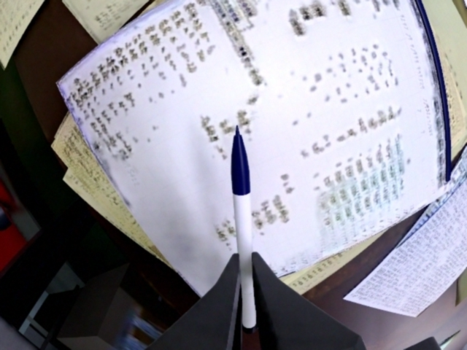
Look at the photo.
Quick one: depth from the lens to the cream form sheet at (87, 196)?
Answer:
approx. 15.2 cm
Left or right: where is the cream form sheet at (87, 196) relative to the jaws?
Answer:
left
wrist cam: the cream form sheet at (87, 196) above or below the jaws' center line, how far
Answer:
up: 1.2 cm
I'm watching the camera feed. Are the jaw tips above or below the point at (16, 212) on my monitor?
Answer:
below
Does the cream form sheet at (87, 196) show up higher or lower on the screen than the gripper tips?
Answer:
higher
